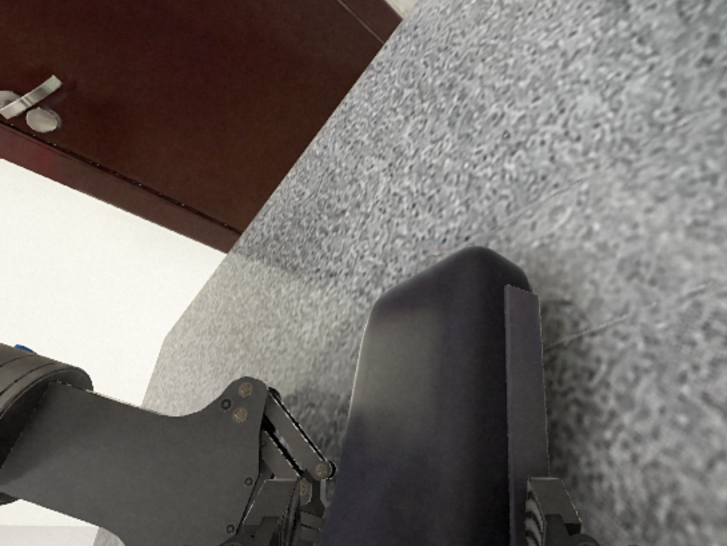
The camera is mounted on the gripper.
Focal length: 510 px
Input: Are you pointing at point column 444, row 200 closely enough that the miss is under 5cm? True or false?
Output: false
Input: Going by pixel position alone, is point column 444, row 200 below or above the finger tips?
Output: In the picture, point column 444, row 200 is above the finger tips.
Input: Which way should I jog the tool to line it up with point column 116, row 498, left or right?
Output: For point column 116, row 498, it's left.
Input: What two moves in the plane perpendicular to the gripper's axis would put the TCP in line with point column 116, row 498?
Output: It's 11.3cm to the left and 3.6cm down in the gripper's frame.
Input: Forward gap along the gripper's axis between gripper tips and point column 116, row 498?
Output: Close to 4.8cm.
